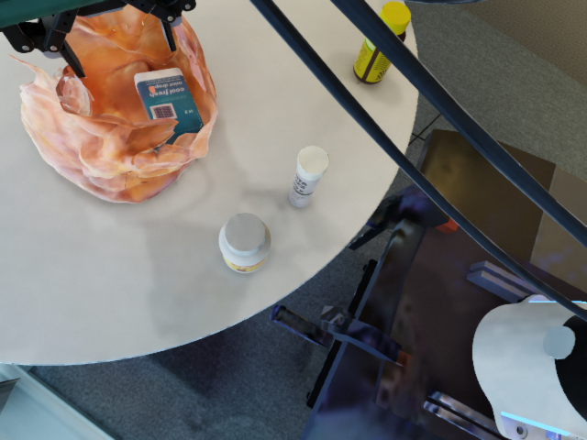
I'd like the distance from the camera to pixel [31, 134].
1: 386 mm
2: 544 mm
1
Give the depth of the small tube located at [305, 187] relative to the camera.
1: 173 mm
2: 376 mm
2
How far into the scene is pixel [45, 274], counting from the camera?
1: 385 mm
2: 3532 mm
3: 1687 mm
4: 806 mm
1
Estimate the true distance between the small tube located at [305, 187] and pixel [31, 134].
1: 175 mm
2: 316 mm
2
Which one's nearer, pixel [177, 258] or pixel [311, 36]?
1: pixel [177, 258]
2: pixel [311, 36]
1
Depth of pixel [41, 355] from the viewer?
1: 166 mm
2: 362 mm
2
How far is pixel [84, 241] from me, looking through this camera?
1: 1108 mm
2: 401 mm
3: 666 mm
2
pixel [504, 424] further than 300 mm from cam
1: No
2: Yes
2
